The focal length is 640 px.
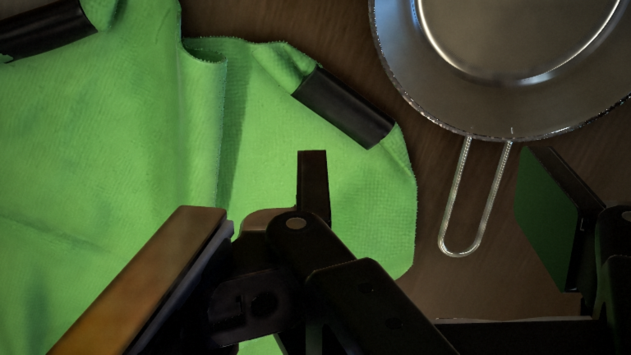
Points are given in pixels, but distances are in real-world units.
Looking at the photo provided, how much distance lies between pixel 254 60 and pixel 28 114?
0.366 feet

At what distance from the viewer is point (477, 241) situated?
0.324 metres

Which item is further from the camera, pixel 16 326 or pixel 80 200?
pixel 16 326

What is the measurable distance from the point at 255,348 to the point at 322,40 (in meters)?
0.193

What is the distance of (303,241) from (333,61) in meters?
0.192

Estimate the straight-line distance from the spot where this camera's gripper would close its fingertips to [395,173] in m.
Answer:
0.150

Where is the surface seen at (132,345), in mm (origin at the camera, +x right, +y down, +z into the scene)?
(-25, 23, 88)

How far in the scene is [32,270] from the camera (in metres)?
0.346

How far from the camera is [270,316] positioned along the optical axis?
0.124m

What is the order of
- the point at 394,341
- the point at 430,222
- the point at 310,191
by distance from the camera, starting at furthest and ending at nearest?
the point at 430,222 > the point at 310,191 > the point at 394,341

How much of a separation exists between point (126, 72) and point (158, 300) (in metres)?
0.218

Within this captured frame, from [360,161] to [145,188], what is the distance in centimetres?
11.1

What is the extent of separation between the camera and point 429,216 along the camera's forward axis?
13.53 inches

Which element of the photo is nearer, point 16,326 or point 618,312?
point 618,312

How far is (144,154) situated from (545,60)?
199mm

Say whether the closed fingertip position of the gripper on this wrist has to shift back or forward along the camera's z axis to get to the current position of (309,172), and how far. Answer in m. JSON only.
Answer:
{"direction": "back", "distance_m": 0.022}

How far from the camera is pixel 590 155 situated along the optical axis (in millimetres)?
327

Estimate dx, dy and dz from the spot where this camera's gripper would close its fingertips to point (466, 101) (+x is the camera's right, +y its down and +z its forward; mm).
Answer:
(42, -35, 124)

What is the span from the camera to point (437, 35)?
291 millimetres

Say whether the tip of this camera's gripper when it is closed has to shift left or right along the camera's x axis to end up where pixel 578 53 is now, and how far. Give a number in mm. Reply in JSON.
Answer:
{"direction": "right", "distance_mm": 94}

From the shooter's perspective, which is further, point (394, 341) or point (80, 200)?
point (80, 200)

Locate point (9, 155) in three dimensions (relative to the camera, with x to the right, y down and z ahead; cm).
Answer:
(-15.1, -1.1, 31.6)

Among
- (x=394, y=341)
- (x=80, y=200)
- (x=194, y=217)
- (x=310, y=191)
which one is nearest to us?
(x=394, y=341)

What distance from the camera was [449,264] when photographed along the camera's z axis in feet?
1.184

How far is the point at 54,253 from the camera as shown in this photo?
34.0 cm

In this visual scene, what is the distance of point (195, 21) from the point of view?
28.6 cm

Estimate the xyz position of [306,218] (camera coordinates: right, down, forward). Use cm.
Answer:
(-0.2, 0.8, 12.5)
